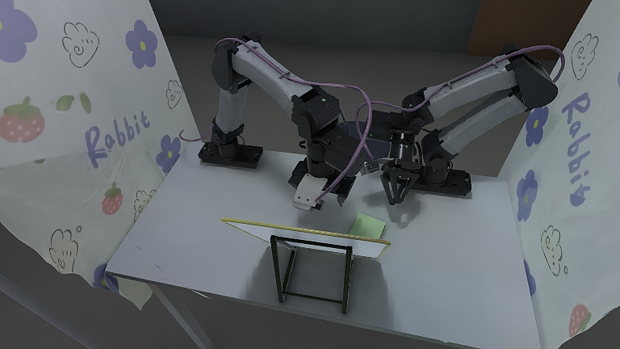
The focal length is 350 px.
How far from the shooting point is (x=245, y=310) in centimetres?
156.8

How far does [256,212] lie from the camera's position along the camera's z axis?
1009 mm

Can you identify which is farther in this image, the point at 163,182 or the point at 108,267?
the point at 163,182

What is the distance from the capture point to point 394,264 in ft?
2.88

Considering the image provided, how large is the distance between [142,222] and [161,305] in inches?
30.70

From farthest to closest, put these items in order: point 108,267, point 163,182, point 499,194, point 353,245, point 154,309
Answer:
point 154,309 > point 163,182 > point 499,194 > point 108,267 > point 353,245

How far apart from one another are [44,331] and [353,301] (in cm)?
150.2

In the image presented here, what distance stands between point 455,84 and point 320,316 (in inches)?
23.63

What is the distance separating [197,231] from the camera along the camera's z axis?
0.97 metres

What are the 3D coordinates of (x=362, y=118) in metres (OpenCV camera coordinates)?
(0.362, -0.390, 2.462)

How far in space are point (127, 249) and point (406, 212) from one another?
0.76 m

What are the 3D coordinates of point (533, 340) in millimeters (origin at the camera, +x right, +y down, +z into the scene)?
(468, 348, 744)

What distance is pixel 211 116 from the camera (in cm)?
255.2

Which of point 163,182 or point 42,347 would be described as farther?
point 42,347

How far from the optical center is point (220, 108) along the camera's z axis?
931mm

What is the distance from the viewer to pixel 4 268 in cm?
176.9

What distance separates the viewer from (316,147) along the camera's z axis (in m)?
0.70

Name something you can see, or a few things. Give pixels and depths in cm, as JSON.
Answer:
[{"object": "black whiteboard stand", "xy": [278, 273], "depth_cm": 74.7}]
